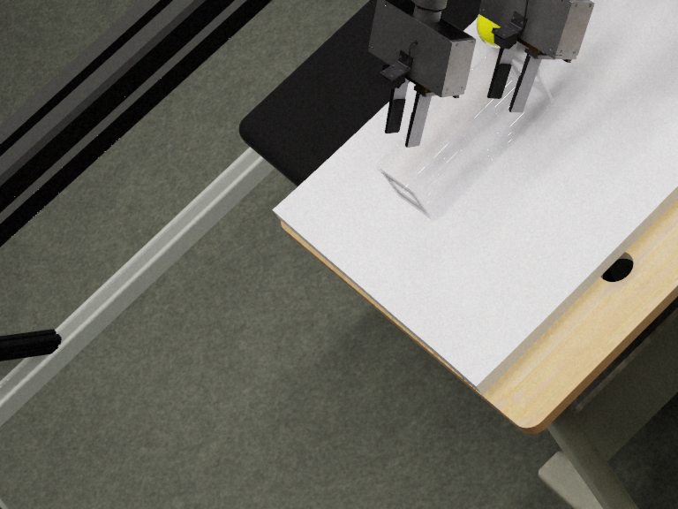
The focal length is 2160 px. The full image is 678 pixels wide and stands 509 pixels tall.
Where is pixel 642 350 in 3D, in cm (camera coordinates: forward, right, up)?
(310.0, 43.6, -13.8)

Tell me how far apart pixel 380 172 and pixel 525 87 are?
0.281m

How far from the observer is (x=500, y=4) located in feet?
9.769

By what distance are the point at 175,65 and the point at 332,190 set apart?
1904 mm

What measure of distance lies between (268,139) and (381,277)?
58.6cm

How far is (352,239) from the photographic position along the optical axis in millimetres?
3093

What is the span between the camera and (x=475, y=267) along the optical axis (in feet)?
9.748

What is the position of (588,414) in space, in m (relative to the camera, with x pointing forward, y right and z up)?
(3.101, 0.359, -0.229)

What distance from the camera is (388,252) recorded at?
3051mm

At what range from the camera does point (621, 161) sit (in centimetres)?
296.8

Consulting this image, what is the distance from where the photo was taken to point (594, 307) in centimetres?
287.2

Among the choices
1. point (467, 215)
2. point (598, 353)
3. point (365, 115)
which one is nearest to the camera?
point (598, 353)

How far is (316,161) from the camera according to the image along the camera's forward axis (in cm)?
347.0

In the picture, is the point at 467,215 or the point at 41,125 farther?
the point at 467,215

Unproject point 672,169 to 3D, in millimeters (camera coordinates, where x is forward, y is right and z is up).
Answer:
(2923, 452, 116)

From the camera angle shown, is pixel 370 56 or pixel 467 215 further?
pixel 370 56

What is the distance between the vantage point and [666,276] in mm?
2852

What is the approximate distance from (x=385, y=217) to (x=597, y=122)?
0.331 m

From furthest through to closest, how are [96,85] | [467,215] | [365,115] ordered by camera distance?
[365,115], [467,215], [96,85]

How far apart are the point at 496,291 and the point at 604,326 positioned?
6.53 inches

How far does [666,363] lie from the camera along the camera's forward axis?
3.151m

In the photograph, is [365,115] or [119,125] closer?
[119,125]

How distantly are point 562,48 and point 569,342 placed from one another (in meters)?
0.397
